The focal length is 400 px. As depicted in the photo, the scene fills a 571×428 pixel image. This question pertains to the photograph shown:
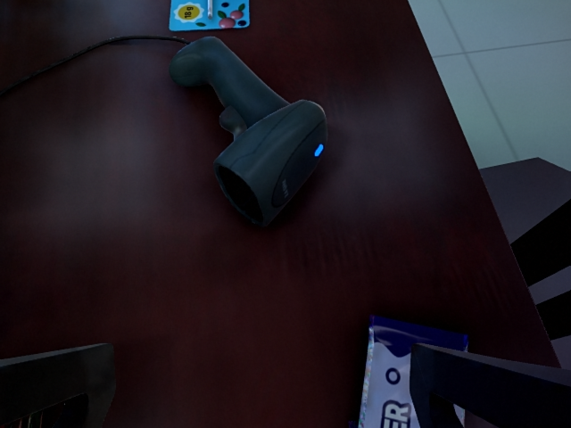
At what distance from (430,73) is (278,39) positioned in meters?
0.141

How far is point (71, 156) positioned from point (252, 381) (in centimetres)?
22.3

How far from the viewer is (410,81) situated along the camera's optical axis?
0.351m

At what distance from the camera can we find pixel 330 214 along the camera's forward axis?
296mm

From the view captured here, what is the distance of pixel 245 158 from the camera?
9.40 inches

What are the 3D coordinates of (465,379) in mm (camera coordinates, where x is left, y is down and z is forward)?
(-34, 32, 77)

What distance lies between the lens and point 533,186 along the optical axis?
882mm

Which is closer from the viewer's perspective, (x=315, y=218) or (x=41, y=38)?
(x=315, y=218)

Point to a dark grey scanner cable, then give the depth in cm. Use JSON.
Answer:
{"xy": [177, 38], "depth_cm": 35.7}

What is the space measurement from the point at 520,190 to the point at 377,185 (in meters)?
0.724

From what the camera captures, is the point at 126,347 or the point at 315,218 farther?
the point at 315,218

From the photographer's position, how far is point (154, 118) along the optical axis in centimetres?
33.6

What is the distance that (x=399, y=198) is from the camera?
301 millimetres

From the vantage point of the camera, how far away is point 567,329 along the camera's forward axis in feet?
1.772

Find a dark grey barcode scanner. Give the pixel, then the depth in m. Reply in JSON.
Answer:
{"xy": [252, 114], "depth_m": 0.283}

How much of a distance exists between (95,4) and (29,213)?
231 millimetres

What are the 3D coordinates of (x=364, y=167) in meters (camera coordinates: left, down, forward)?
(-0.061, -0.036, 0.313)

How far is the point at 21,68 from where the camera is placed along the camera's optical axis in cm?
36.2
